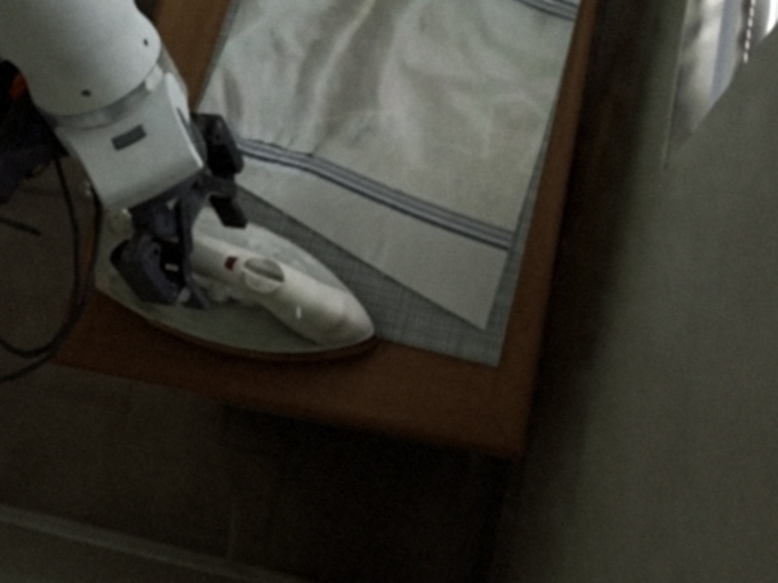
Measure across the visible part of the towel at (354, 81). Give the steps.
Physical span ≈ 31.6 cm
Endpoints: (228, 36), (539, 148)
Apparent span = √((539 - 228)² + (148 - 36)²) = 331 px
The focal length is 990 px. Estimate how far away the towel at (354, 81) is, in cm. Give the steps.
Distance from the camera = focal length · physical span / apparent span = 990 · 31.6 / 331 = 94.5 cm
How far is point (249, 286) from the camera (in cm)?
74.8
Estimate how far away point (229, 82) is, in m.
0.939
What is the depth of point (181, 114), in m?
0.612
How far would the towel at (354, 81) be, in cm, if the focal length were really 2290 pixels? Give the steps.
Distance from the camera = focal length · physical span / apparent span = 2290 · 31.6 / 331 = 218.6 cm
